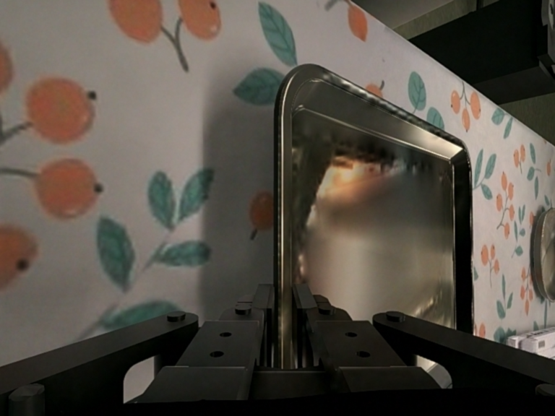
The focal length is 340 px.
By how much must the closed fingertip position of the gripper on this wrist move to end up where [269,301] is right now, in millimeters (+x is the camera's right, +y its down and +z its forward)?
(-5, -11, -22)

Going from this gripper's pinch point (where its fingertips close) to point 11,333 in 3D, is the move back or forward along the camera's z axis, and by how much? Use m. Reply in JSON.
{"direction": "back", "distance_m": 0.026}

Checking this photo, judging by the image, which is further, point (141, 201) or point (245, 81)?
point (245, 81)

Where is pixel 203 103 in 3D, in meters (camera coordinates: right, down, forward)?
(-0.034, -0.048, 0.156)

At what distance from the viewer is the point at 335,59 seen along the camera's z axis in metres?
0.217

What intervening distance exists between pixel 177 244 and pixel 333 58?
0.502 ft

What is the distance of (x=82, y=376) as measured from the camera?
0.067m

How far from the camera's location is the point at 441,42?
0.673 m

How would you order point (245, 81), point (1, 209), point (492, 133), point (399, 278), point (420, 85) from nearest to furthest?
point (1, 209)
point (245, 81)
point (399, 278)
point (420, 85)
point (492, 133)

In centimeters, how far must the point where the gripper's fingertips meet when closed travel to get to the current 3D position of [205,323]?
6.6

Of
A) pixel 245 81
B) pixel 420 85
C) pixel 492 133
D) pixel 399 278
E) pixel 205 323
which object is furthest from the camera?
pixel 492 133

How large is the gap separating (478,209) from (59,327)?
385 millimetres

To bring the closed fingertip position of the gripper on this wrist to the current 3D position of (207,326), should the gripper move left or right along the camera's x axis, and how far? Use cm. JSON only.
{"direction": "left", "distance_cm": 1.7}

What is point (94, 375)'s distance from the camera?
0.068 meters

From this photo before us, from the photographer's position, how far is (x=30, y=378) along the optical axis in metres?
0.061

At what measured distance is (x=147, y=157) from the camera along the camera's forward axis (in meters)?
0.139

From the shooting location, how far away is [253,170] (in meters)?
0.173

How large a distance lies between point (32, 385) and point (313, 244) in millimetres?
125

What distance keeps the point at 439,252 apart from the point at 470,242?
4.7 cm

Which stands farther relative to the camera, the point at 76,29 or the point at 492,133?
the point at 492,133

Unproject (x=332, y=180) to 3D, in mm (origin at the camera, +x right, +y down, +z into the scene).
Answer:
(29, -14, 180)

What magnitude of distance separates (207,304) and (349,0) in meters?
0.215

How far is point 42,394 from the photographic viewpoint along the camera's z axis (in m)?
0.057

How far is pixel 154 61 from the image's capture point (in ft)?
0.465

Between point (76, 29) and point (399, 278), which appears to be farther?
point (399, 278)

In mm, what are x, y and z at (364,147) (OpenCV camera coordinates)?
(53, -36, 204)

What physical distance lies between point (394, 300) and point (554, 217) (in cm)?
48.0
